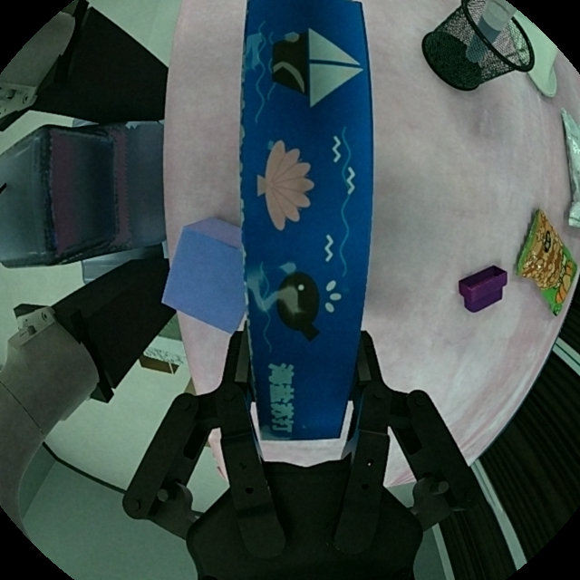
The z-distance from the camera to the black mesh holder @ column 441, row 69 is 15.2 centimeters.
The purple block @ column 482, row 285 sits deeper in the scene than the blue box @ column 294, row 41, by 17.2 centimeters.
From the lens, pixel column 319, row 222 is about 7.9 centimeters away.
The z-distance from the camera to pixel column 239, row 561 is 4.4 centimeters.
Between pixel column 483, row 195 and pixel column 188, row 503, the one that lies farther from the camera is pixel column 483, row 195.
